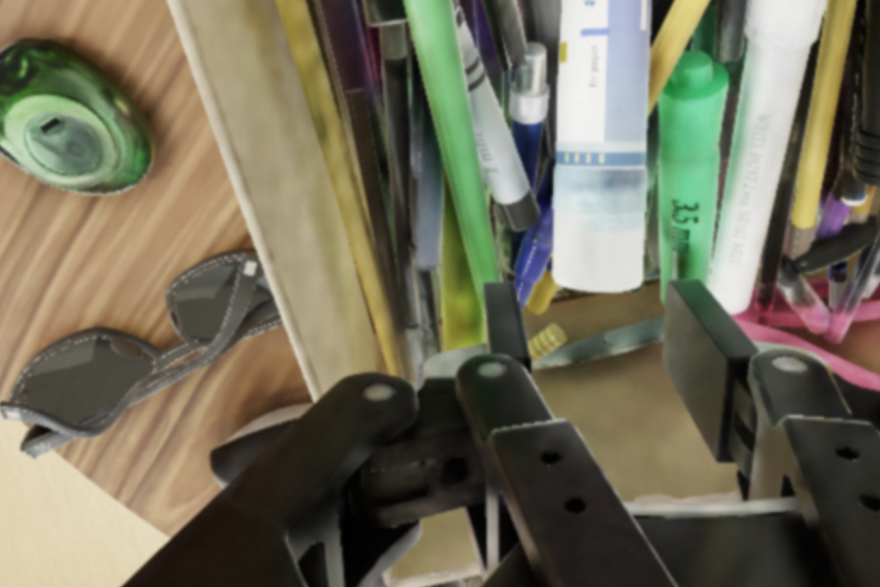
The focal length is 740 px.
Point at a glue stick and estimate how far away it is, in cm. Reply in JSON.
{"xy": [605, 29], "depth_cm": 17.5}
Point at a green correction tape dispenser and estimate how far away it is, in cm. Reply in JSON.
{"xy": [79, 130], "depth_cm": 22.9}
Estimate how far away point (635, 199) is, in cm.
18.1
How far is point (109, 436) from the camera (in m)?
0.320
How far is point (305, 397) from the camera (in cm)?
31.9
